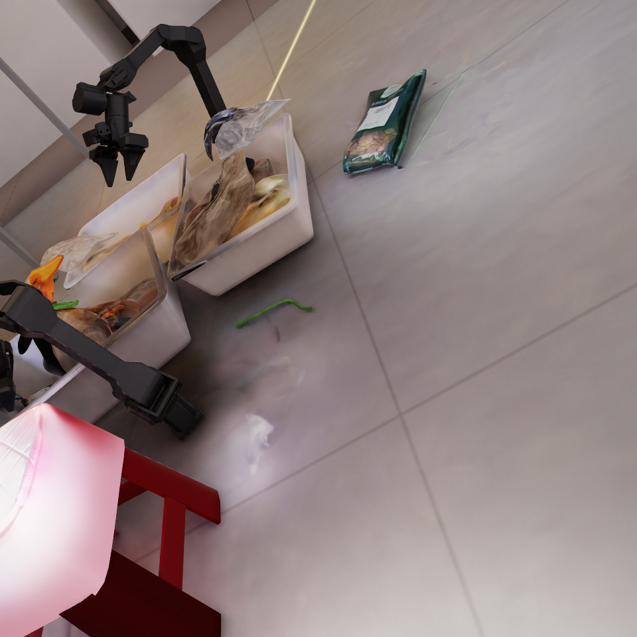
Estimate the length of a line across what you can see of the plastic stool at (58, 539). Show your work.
Physical size ≈ 26.9 cm
Edges: (58, 408), (58, 617)
Apparent size = 617 − 408 = 209 px
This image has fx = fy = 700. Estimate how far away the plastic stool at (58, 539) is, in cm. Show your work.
Depth = focal length × physical size / apparent size = 700 × 26.9 / 209 = 90.1 cm
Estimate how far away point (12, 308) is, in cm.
121.1
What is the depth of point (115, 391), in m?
1.289
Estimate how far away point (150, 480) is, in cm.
103.8
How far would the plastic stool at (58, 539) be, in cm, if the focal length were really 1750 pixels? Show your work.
Depth = focal length × physical size / apparent size = 1750 × 26.9 / 209 = 225.2 cm
